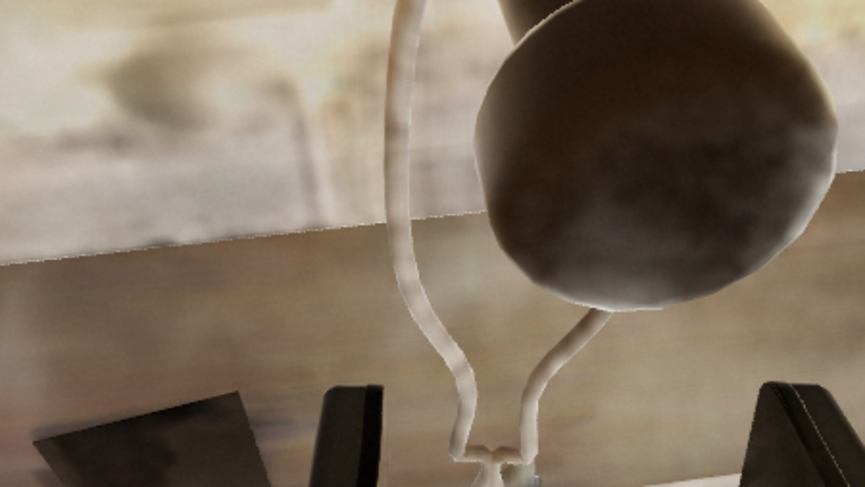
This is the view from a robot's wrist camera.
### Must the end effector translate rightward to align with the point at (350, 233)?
no

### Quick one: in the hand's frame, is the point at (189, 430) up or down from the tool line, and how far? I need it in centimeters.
down by 5.6 centimeters

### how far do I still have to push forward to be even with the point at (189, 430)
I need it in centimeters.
6.3 centimeters

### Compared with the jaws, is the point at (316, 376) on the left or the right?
left

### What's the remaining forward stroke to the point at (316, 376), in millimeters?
63 millimeters

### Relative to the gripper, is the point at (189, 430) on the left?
yes

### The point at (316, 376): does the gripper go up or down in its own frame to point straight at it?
down

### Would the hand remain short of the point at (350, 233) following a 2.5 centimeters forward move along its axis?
yes

